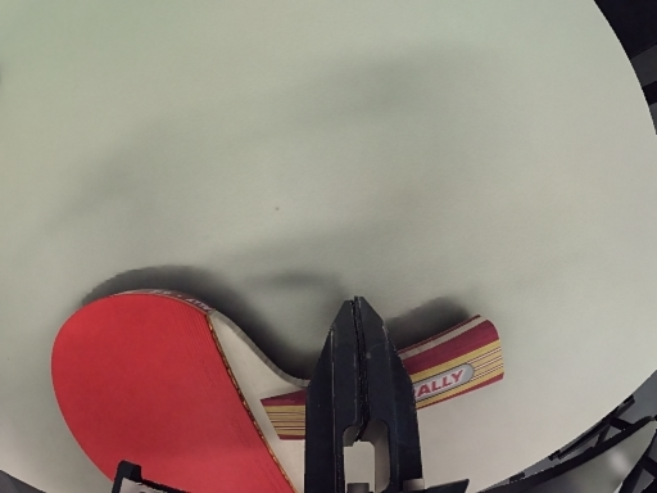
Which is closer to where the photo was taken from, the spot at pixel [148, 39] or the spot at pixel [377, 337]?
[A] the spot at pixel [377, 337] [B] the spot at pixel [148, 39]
[A]
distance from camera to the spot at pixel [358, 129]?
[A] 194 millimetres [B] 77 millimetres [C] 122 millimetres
[C]
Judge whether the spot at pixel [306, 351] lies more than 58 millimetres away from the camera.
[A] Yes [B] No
[A]
